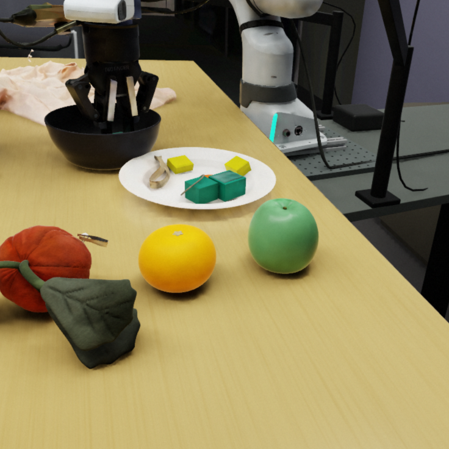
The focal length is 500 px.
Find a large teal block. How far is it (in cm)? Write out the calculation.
Location: (232, 180)
Opposite edges: (217, 188), (246, 178)
Size in pixels = √((246 − 217)² + (188 − 178)²) = 31 px
Physical size ≈ 4.4 cm
Depth = focal length × physical size / size in pixels = 500 × 4.4 / 31 = 71.0 cm
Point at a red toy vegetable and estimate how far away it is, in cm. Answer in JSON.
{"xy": [61, 288], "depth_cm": 40.2}
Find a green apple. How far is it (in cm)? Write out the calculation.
Location: (277, 229)
Opposite edges: (283, 198), (283, 273)
Size in pixels = 273 − 198 = 75 px
Physical size ≈ 8.3 cm
Depth = focal length × physical size / size in pixels = 500 × 8.3 / 75 = 55.3 cm
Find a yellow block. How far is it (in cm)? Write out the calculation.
Location: (179, 164)
Opposite edges: (168, 167), (191, 161)
Size in pixels = √((191 − 168)² + (167 − 161)²) = 24 px
Physical size ≈ 3.6 cm
Depth = focal length × physical size / size in pixels = 500 × 3.6 / 24 = 75.0 cm
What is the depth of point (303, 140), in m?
1.174
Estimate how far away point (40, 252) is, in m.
0.434
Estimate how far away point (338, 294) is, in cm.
53.2
